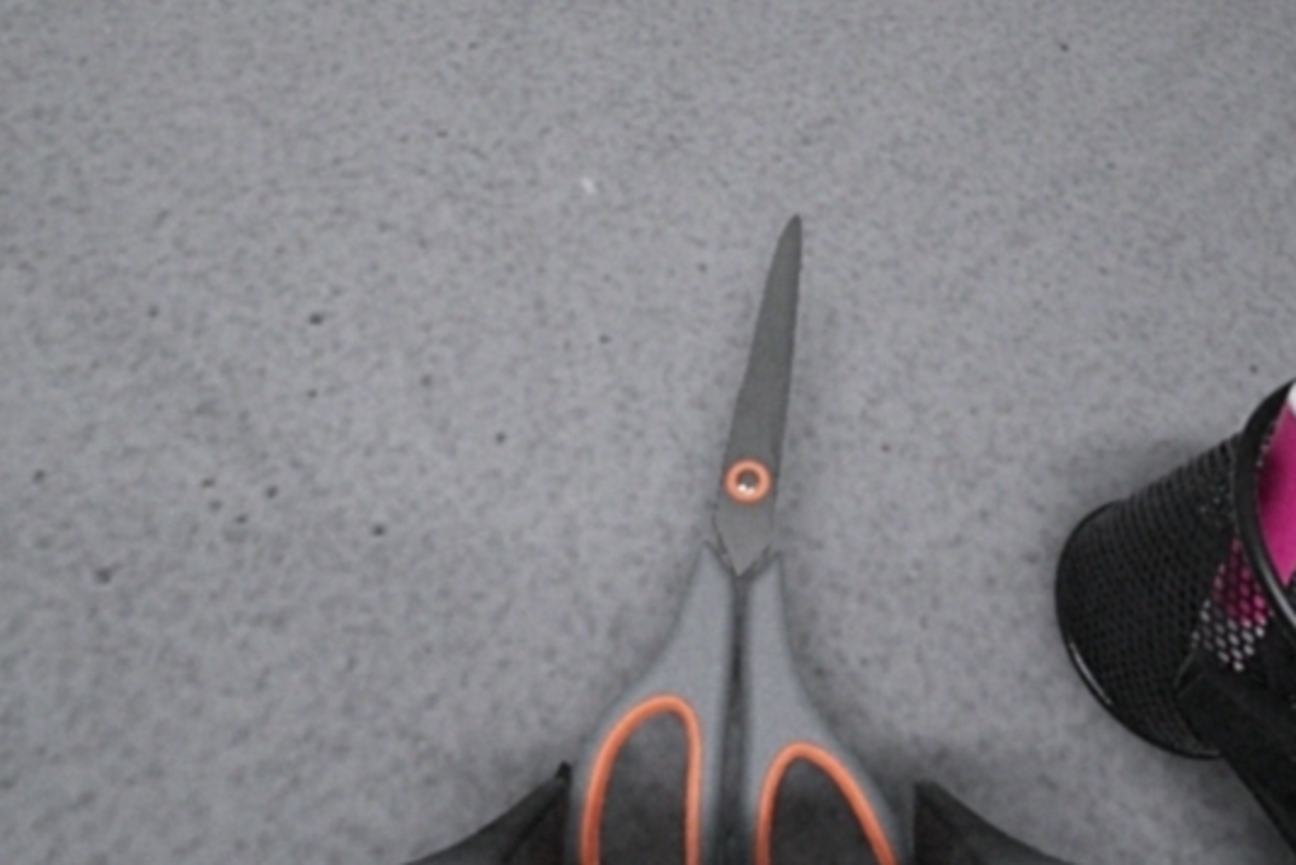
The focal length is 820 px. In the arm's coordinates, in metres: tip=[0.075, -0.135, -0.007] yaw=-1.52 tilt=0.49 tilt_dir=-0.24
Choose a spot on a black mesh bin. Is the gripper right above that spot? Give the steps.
Black mesh bin: at (1147, 611)
Where the gripper would land: (712, 825)
Offset right in the image ≈ 0.115 m
Offset up in the image ≈ 0.052 m
Image right, in the arm's axes = (cos(yaw), sin(yaw)) = (cos(-1.52), sin(-1.52)) = (0.051, -0.999)
Image up, in the arm's axes = (-sin(yaw), cos(yaw)) = (0.999, 0.051)
Move = offset right · image right + offset up · image up = 0.115 · (0.051, -0.999) + 0.052 · (0.999, 0.051) = (0.058, -0.112) m
Goal = tip + move = (0.075, -0.135) + (0.058, -0.112) = (0.133, -0.247) m
Length of the move = √(0.058² + (-0.112)²) = 0.126 m
Lined up (within 0.02 m)? 0.126 ≥ 0.02, so no
